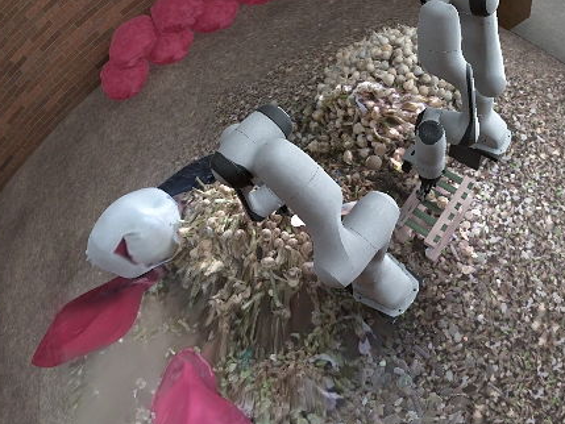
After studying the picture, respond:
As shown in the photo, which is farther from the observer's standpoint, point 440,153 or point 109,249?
point 109,249

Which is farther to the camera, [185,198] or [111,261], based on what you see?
[185,198]

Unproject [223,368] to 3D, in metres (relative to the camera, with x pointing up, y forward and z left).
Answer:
(-0.618, 1.254, 0.241)

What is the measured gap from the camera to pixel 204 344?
131.3cm

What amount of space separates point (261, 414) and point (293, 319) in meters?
0.379

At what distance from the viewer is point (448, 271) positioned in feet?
3.691

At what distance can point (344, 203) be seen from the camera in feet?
4.482

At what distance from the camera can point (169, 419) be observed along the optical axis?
3.870ft

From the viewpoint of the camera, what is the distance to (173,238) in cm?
147.8

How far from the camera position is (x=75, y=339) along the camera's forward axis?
1.561m

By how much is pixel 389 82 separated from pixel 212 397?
1.473m

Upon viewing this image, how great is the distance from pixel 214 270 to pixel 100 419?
0.985m

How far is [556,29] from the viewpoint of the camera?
1.367 metres

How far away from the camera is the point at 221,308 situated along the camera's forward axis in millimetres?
1310

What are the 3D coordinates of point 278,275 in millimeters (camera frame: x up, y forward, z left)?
(-247, 1309, 16)

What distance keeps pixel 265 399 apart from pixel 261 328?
11.13 inches

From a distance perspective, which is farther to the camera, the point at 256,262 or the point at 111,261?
the point at 111,261

